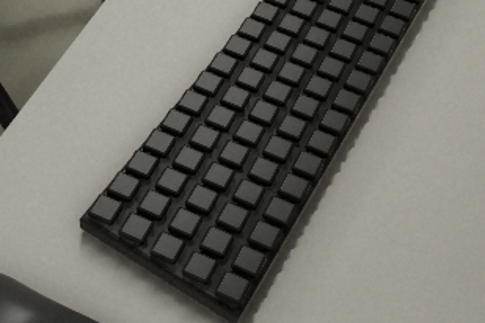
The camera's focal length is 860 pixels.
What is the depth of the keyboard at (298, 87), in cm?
51.8
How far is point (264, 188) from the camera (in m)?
0.469
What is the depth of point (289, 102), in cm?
50.9
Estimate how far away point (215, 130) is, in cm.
48.7
